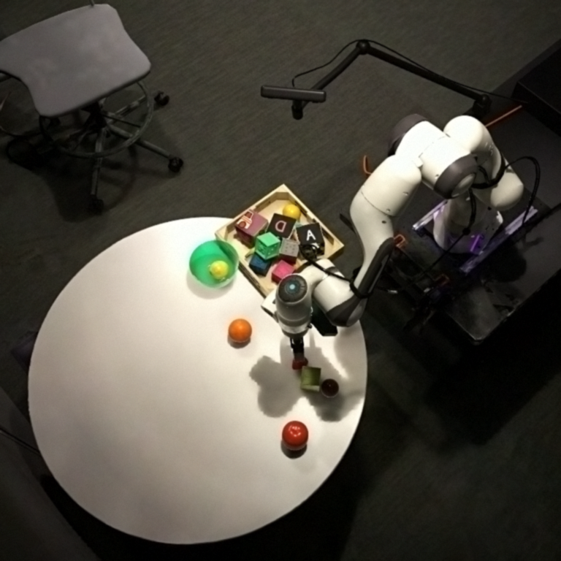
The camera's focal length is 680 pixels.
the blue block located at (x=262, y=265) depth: 2.07 m
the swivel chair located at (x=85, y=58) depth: 2.71 m
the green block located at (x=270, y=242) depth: 2.05 m
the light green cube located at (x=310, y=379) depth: 1.92 m
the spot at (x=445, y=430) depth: 2.62 m
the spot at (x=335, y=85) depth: 3.39 m
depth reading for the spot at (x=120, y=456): 1.89 m
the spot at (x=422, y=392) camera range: 2.69 m
